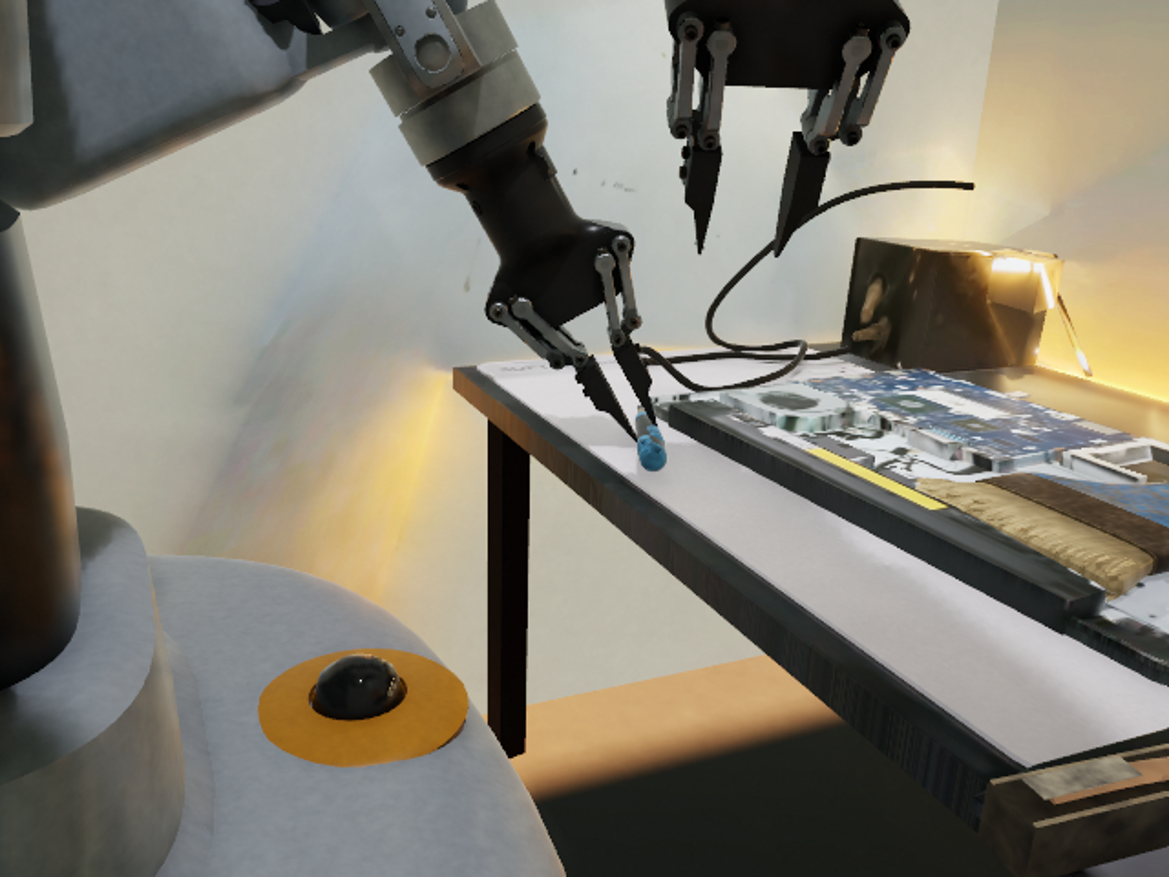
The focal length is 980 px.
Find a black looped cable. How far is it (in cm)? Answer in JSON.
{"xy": [795, 362], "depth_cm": 77.5}
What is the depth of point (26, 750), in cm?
28.5
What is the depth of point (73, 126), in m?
0.460
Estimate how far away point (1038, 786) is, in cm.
25.3
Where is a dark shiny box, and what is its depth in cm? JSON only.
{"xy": [970, 316], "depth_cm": 80.4}
